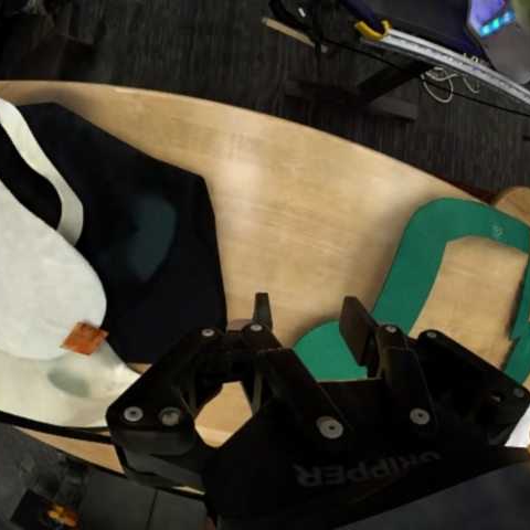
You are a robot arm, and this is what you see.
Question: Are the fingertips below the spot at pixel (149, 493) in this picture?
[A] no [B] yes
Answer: [A]

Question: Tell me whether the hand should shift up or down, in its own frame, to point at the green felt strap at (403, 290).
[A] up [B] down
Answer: [B]

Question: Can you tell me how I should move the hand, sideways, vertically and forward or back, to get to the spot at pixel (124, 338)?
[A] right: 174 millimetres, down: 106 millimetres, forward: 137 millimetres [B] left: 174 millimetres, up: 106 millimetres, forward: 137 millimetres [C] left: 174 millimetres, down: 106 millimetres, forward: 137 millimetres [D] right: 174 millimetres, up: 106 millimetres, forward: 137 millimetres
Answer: [C]

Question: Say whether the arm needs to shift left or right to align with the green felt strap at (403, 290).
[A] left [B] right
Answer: [B]

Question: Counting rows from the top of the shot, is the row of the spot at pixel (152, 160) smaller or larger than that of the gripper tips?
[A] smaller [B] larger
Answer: [A]

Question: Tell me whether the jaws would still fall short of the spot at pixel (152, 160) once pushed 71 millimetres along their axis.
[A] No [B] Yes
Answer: [B]

